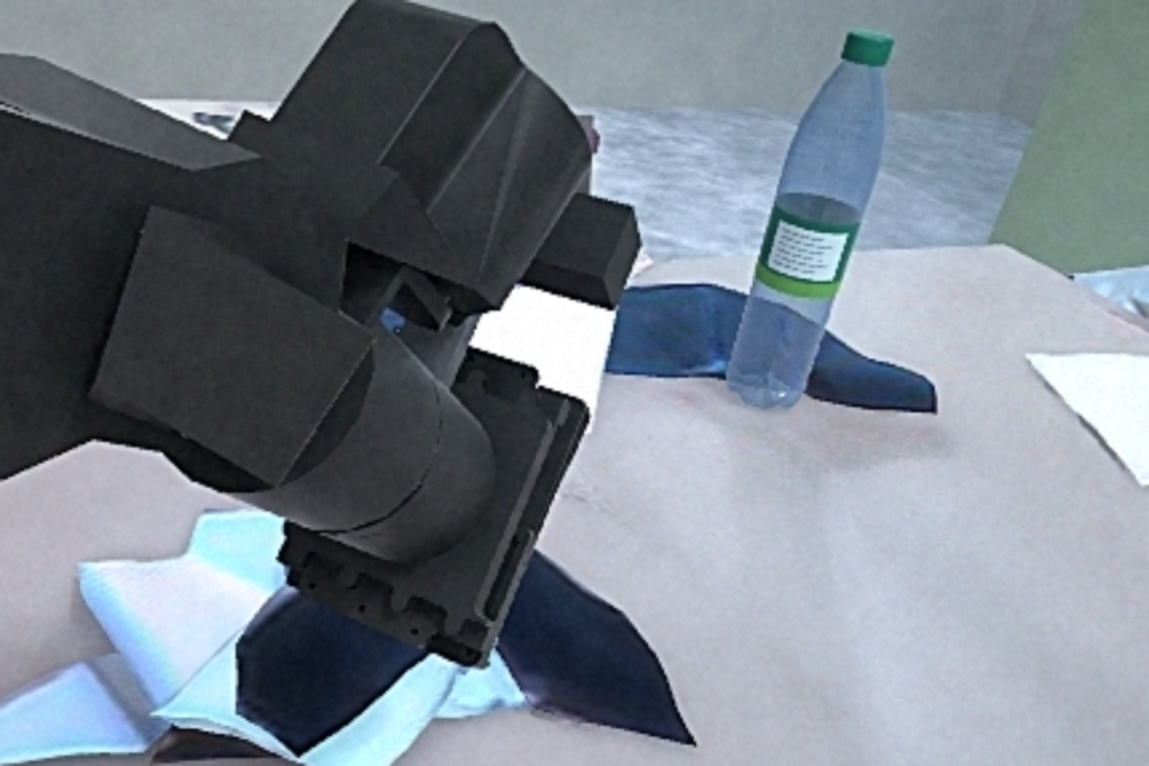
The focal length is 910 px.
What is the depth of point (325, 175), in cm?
18.9
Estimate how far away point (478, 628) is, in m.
0.29
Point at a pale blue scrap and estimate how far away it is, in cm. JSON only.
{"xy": [397, 724], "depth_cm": 43.6}
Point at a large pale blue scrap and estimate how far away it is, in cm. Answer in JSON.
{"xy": [151, 606], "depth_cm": 47.1}
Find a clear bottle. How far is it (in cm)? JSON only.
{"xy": [796, 312], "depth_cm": 68.7}
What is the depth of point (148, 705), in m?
0.44
